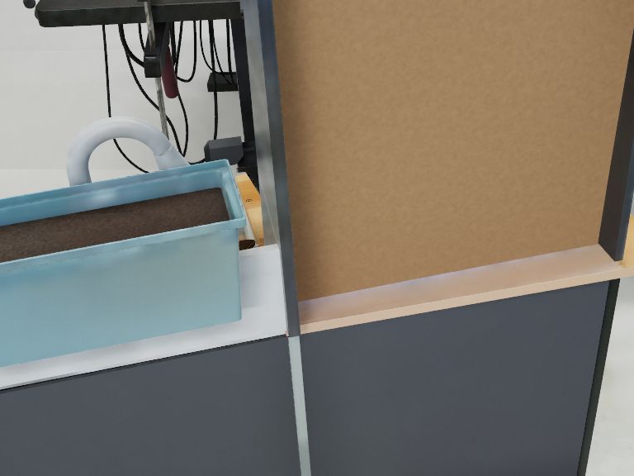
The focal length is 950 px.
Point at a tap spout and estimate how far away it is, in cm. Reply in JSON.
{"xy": [130, 125], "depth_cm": 83.0}
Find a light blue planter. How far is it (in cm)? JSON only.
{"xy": [40, 260], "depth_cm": 76.2}
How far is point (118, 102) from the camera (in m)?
2.535
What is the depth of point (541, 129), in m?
0.880
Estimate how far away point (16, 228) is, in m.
0.839
